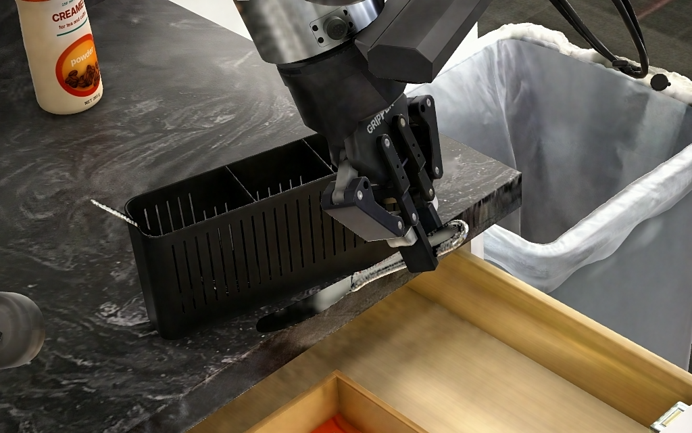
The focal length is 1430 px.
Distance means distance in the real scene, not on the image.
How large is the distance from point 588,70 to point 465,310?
1.740ft

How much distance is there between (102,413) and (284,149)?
0.873 feet

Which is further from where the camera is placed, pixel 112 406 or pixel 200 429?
pixel 200 429

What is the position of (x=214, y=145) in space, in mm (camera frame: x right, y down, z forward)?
(-130, -70, 1418)

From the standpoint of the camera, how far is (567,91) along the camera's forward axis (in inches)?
72.58

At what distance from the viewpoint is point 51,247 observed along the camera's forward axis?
1.30 m

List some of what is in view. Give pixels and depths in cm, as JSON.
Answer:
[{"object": "black cutlery box", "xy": [274, 222], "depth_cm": 116.4}, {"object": "creamer bottle", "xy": [73, 88], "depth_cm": 146.4}, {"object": "silver utensil", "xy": [123, 216], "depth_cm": 110.3}, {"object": "butter knife", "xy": [330, 293], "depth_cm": 105.5}]

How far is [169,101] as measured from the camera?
1.49m

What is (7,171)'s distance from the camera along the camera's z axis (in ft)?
4.62

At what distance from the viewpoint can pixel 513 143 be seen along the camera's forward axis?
192.1 cm

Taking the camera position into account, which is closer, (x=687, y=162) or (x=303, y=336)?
(x=303, y=336)

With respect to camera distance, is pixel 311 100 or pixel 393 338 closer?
pixel 311 100

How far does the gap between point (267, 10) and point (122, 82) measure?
687 mm

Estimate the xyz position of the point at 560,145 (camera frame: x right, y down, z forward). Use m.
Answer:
(0.282, -0.094, 1.882)

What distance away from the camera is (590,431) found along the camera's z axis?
1.27m

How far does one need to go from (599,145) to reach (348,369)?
61.3 centimetres

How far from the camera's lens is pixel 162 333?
1.18 m

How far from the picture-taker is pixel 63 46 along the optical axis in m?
1.43
